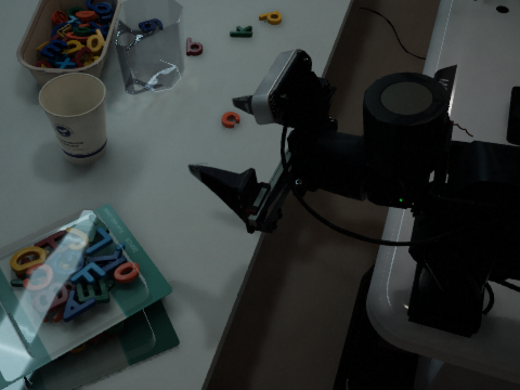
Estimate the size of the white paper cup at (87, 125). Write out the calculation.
True span ≈ 10.4 cm
Opposite edges: (62, 74), (102, 156)
Span in pixels = √((102 − 62)² + (156 − 74)²) = 91 px
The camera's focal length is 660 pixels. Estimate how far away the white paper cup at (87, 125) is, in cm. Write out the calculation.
Distance from the camera = focal length × true span ÷ span in pixels = 660 × 10.4 ÷ 91 = 75.4 cm
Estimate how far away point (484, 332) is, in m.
0.651
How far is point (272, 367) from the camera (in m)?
1.421
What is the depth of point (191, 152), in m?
0.799
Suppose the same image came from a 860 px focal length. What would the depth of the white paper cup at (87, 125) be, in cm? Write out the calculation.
Distance from the camera = focal length × true span ÷ span in pixels = 860 × 10.4 ÷ 91 = 98.3 cm
